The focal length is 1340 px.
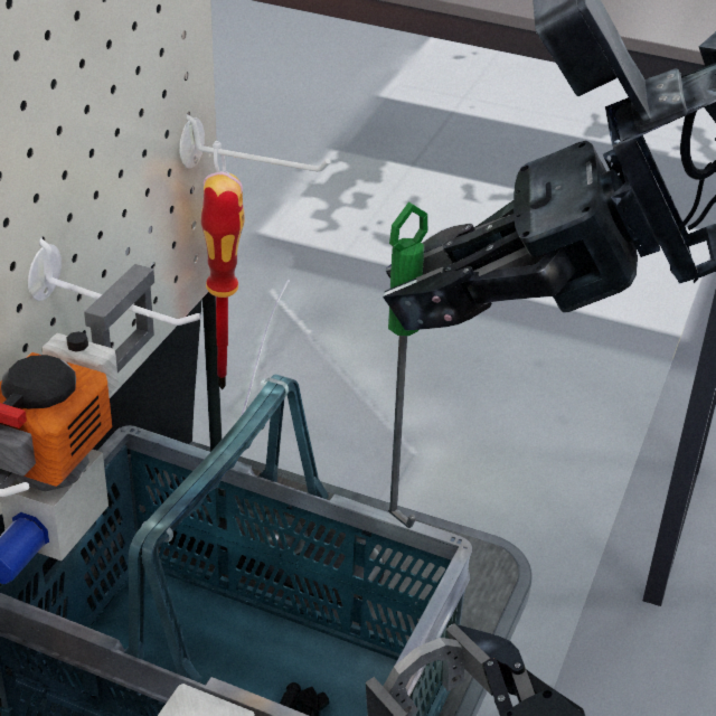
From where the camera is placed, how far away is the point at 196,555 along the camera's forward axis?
1108 mm

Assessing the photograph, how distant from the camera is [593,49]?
2.136ft

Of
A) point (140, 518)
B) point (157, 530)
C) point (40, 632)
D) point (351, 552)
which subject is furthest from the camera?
point (140, 518)

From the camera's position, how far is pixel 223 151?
91.5 cm

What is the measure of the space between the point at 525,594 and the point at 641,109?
22.38 inches

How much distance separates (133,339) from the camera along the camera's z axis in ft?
2.624

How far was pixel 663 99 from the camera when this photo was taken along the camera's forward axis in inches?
26.83

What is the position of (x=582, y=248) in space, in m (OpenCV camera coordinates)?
(0.119, -0.058, 0.712)

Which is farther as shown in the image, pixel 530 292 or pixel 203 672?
pixel 203 672

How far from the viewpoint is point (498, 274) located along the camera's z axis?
72.4 centimetres

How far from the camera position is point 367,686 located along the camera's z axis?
2.462 feet

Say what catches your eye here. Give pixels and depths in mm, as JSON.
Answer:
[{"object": "blue plug", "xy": [13, 562], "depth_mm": 715}]

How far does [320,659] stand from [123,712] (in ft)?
0.617

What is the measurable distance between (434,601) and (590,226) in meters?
0.338

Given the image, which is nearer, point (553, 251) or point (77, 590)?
point (553, 251)

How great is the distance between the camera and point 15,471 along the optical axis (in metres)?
0.691

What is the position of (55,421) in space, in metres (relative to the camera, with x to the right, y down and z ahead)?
(-0.156, 0.033, 0.692)
